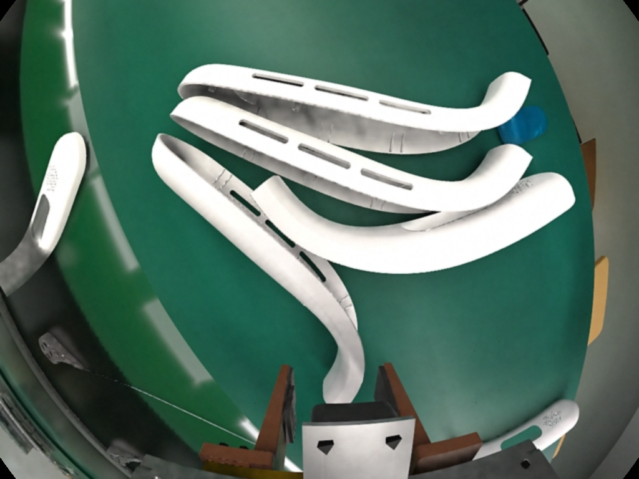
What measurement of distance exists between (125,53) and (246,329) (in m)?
0.25

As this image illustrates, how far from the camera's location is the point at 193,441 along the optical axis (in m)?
0.25

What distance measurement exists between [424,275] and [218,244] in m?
0.14

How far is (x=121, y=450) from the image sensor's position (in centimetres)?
27.7

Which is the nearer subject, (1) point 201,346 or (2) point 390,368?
(2) point 390,368

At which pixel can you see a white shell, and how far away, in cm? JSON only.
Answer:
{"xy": [371, 131], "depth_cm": 15.0}

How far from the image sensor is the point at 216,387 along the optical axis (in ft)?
0.73

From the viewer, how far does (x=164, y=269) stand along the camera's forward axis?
17.6cm

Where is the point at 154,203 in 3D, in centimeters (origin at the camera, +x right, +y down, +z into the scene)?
(-11.8, -2.6, 16.5)

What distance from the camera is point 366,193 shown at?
0.11 m

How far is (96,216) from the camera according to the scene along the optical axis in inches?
7.33

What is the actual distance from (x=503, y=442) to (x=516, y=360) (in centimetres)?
13.4

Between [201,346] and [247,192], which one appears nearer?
[247,192]

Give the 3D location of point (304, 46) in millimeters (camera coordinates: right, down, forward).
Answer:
(-10, -125, 141)

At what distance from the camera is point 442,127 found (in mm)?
105

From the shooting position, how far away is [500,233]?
114 millimetres

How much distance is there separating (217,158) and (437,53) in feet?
0.55
